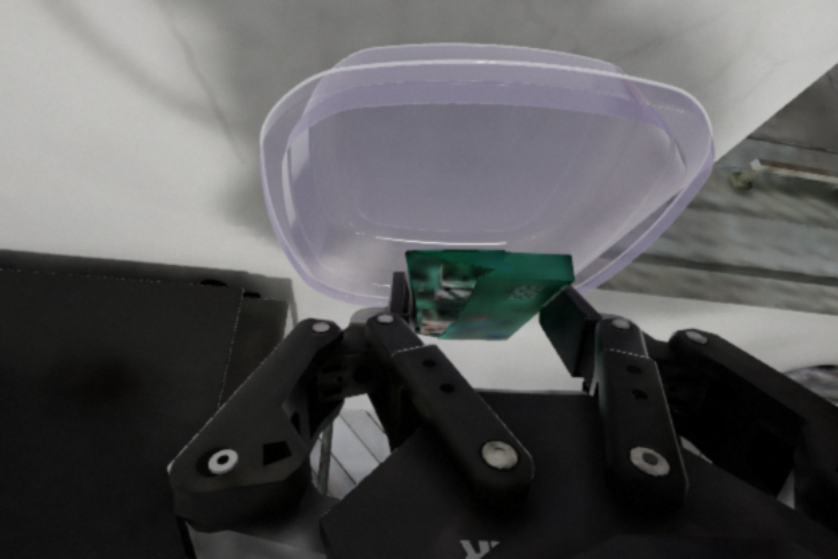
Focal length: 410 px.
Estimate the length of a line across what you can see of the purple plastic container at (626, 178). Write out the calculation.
Actual span: about 15.8 cm
Edges: (262, 183), (714, 156)
Apparent span = sqrt((714 - 262)^2 + (183 - 156)^2) = 453 px
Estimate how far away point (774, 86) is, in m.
0.165
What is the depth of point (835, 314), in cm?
36.5
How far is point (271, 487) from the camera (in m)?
0.070
